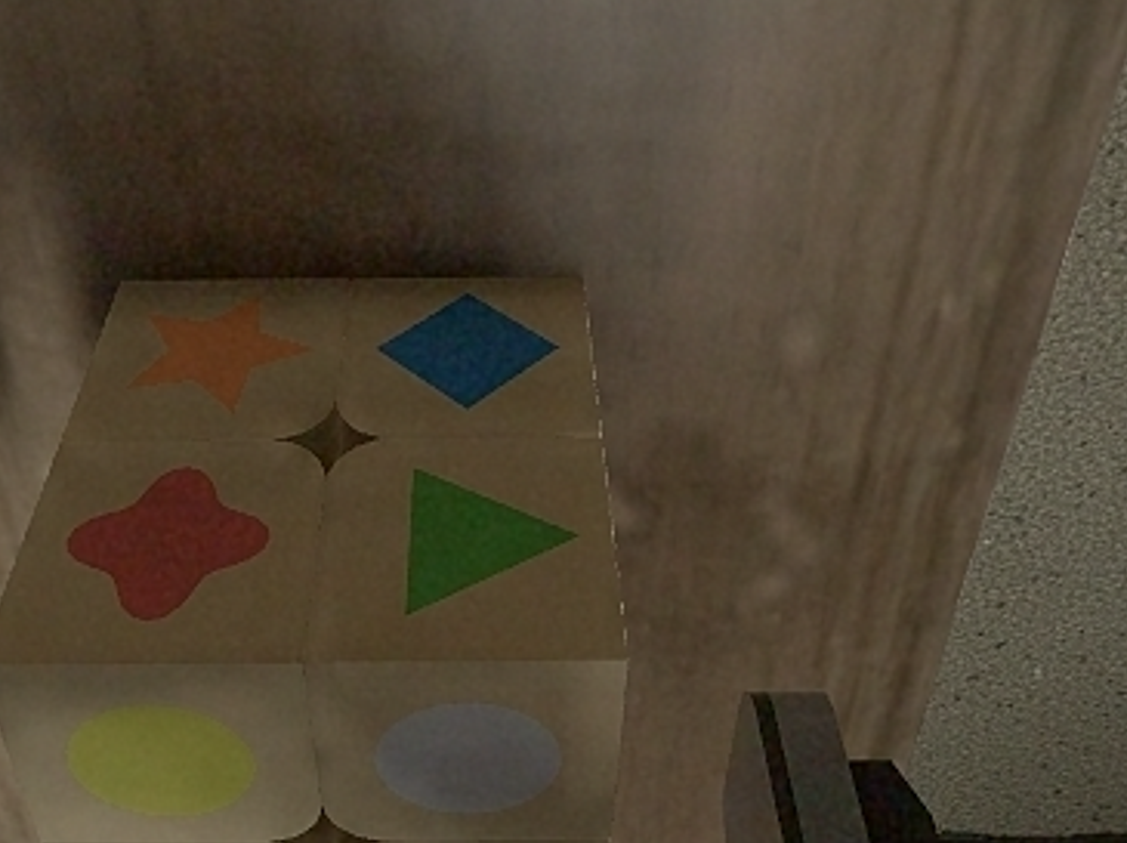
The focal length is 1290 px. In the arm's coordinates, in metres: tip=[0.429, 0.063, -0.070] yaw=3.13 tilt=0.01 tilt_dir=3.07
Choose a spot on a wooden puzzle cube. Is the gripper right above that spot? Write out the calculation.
Wooden puzzle cube: pixel (267, 504)
Spot straight below the gripper: (357, 613)
Offset right in the picture ≈ -0.005 m
Offset up in the picture ≈ 0.024 m
Picture right, in the arm's axes = (cos(yaw), sin(yaw)) = (cos(3.13), sin(3.13)) = (-1.000, 0.012)
Picture up, in the arm's axes = (-sin(yaw), cos(yaw)) = (-0.012, -1.000)
Move = offset right × picture right + offset up × picture up = -0.005 × (-1.000, 0.012) + 0.024 × (-0.012, -1.000) = (0.005, -0.024) m
New position = tip + move = (0.429, 0.063) + (0.005, -0.024) = (0.434, 0.039) m
Length of the move = √(0.005² + (-0.024)²) = 0.025 m
Lined up (within 0.02 m)? 0.025 ≥ 0.02, so no
